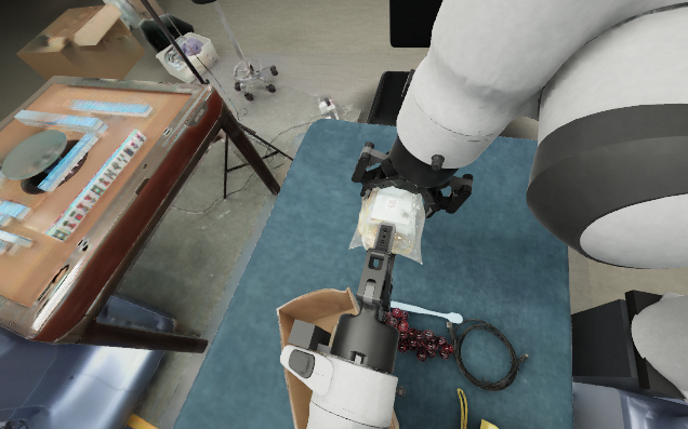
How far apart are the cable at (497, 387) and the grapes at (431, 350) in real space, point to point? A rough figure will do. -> 13 cm
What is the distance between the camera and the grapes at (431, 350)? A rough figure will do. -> 53 cm
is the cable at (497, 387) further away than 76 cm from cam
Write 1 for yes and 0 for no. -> 0
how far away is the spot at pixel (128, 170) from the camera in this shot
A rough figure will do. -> 98 cm
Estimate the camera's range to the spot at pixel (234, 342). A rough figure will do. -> 63 cm
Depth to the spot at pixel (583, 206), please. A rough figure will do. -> 13 cm
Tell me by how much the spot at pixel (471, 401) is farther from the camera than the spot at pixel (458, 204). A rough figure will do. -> 16 cm
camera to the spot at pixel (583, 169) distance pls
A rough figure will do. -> 13 cm
